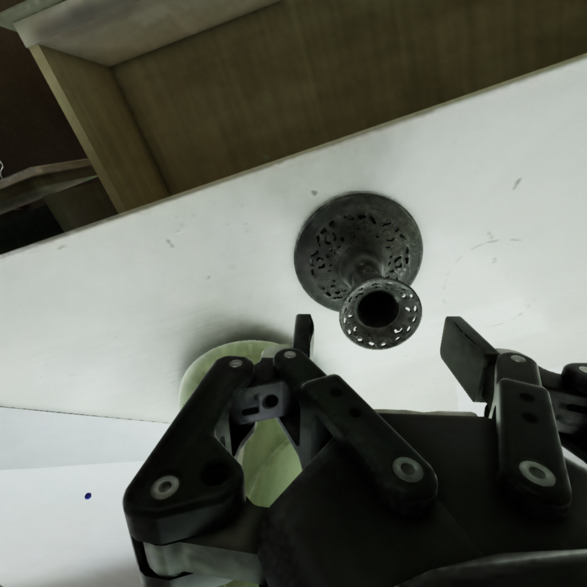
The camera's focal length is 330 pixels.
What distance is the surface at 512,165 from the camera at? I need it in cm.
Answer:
22.0
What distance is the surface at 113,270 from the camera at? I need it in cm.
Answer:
26.3
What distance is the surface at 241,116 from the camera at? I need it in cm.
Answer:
42.4
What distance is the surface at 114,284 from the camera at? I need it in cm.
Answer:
26.8
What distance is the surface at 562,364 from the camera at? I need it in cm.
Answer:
28.8
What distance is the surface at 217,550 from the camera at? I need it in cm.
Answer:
6.6
